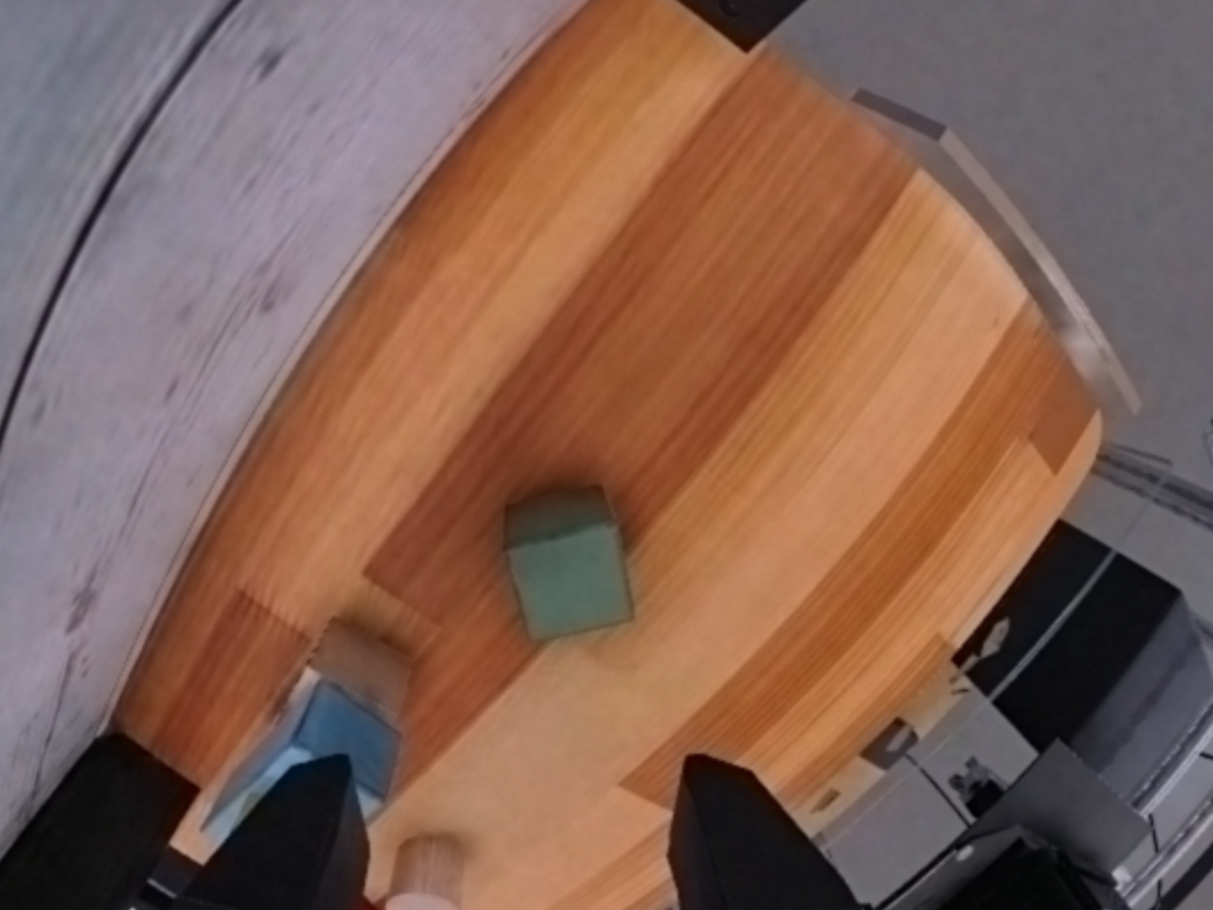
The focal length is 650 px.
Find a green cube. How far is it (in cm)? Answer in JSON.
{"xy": [580, 594], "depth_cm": 15.8}
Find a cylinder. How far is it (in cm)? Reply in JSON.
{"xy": [419, 860], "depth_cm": 20.4}
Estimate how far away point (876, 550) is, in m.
0.19
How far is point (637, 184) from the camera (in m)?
0.16
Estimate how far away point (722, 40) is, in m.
0.15
